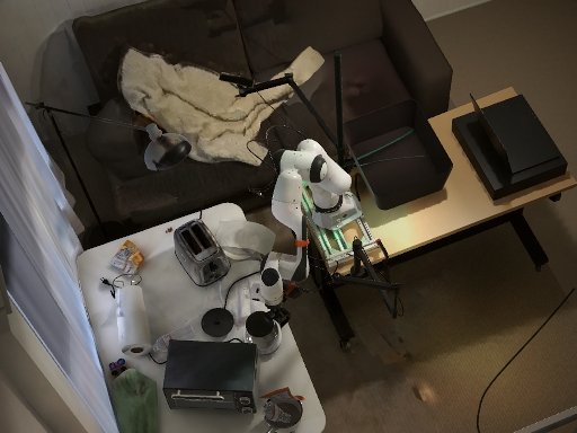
[INFO] the floor lamp seen at (x=163, y=147) depth from viewpoint: 383 centimetres
[INFO] real distance the silver toaster seen at (x=193, y=246) to the white paper sheet seen at (x=247, y=239): 25 centimetres
[INFO] Distance (the black toaster oven seen at (x=195, y=377), the floor lamp seen at (x=163, y=147)): 93 centimetres
[INFO] the white paper sheet seen at (x=247, y=239) range from camera: 426 centimetres
[INFO] the black toaster oven seen at (x=195, y=377) depth from viewpoint: 374 centimetres
[INFO] sensor-to-spot at (x=337, y=114) distance: 408 centimetres
[INFO] the green cloth seen at (x=140, y=397) camera distance: 389 centimetres
[INFO] the white paper towel roll seen at (x=131, y=336) depth estimate: 394 centimetres
